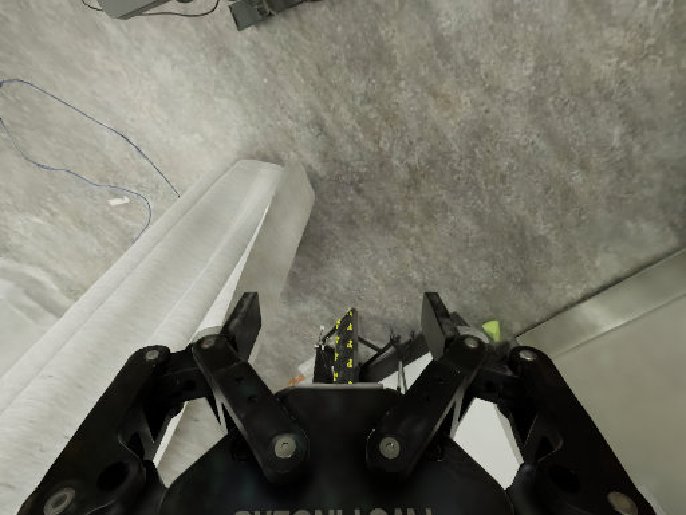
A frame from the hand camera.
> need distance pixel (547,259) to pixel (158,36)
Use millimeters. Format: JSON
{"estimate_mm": 1907}
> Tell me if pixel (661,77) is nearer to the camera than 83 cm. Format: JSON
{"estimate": false}
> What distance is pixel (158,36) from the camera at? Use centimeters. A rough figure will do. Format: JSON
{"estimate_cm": 112}
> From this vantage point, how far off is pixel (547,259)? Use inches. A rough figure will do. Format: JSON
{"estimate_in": 60}
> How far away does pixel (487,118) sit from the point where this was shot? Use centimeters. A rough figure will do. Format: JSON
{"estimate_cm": 122}
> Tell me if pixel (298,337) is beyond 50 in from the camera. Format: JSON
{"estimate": true}
